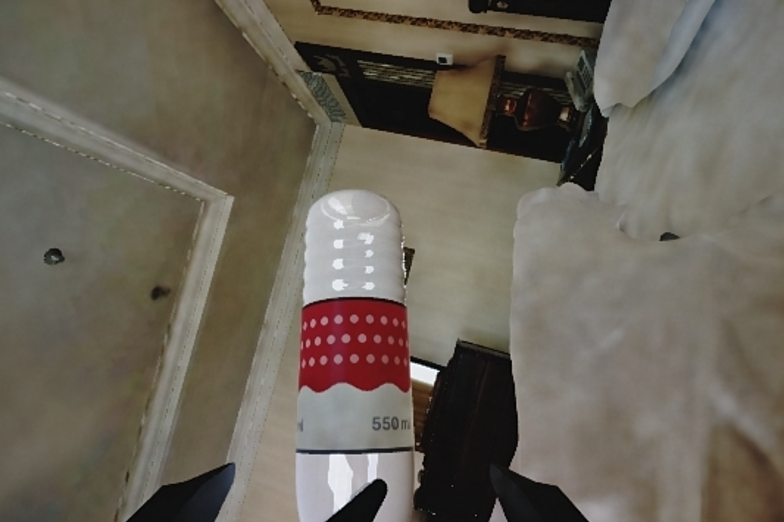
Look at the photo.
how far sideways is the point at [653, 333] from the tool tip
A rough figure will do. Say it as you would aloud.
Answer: right: eleven inches
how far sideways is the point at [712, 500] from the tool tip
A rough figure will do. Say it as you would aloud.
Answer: right: seven inches
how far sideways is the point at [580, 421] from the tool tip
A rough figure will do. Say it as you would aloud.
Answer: right: nine inches
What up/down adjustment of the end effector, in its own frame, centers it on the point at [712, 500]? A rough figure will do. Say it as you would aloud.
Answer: down: two inches
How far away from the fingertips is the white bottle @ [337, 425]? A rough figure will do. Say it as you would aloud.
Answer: one inch
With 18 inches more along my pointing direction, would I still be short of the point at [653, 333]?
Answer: no
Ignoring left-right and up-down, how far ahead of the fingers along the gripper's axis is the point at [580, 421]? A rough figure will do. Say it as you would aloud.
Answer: eleven inches
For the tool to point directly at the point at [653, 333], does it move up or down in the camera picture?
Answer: up
